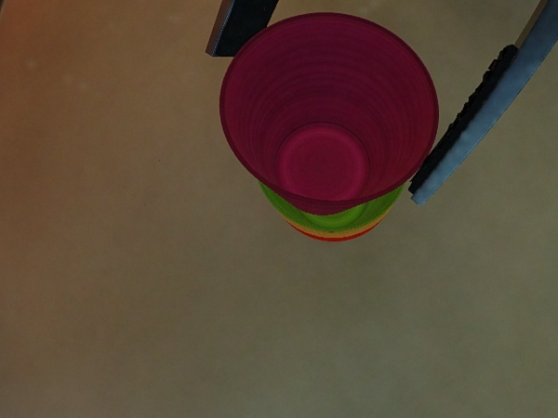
1. distance from camera to the purple plastic cup seen at 307,106, in cm?
Around 17.4 cm.
2. Check: point 353,386 nearer than 12 cm to camera?
Nope.
3. Is it more than 51 cm from the camera to point 226,214?
Nope.
4. Need depth of point 141,297 from the camera. I need it in cm.
Around 28.0 cm.
5. Looking at this photo, what's the depth of point 203,81, in cm?
Around 31.7 cm.
